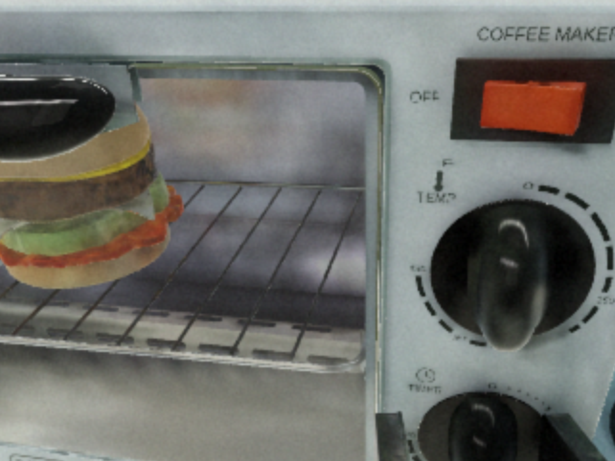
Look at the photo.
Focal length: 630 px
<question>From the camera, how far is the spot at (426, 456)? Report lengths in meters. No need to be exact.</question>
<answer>approximately 0.18 m</answer>
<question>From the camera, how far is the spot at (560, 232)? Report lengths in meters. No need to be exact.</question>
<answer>approximately 0.14 m</answer>
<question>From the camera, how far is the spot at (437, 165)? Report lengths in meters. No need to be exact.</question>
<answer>approximately 0.14 m</answer>
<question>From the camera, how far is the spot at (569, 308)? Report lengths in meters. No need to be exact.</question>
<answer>approximately 0.14 m</answer>
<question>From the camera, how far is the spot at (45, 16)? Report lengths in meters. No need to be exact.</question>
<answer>approximately 0.15 m</answer>
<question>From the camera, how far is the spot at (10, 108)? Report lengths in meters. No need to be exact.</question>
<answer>approximately 0.14 m</answer>
